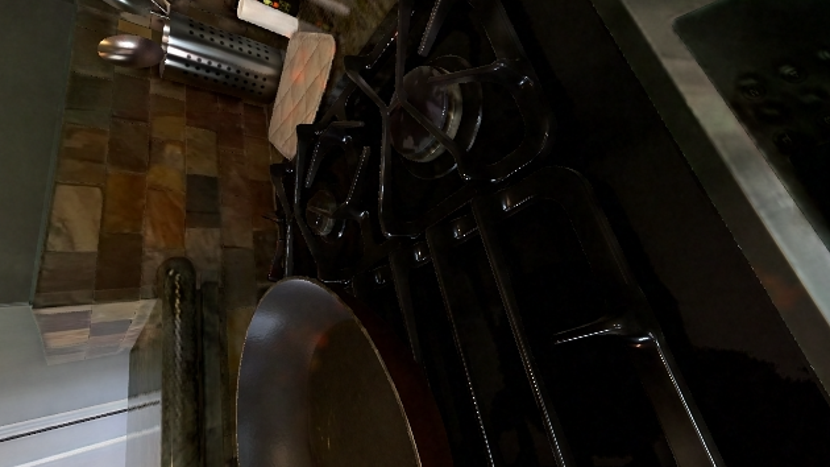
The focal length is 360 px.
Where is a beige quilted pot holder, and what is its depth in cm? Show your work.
Location: (304, 98)
Edge pixels: (286, 158), (315, 33)
Size in the image = sqrt((315 - 286)^2 + (158 - 33)^2) = 128 px
Physical size ≈ 20.7 cm
Depth = focal length * physical size / size in the image = 360 * 20.7 / 128 = 58.2 cm
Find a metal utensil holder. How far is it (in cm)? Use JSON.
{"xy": [241, 74], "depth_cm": 65.7}
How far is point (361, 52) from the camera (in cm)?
47.6
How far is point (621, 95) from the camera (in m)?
0.234
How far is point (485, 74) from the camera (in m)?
0.249
